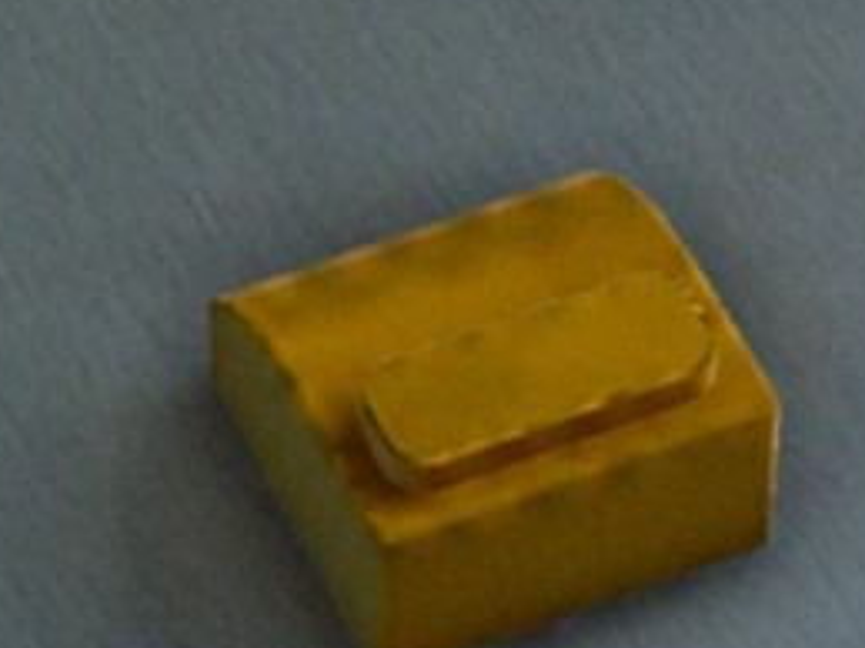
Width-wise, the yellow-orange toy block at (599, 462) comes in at 4 centimetres.
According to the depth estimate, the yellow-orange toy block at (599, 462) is 45 centimetres from the camera.
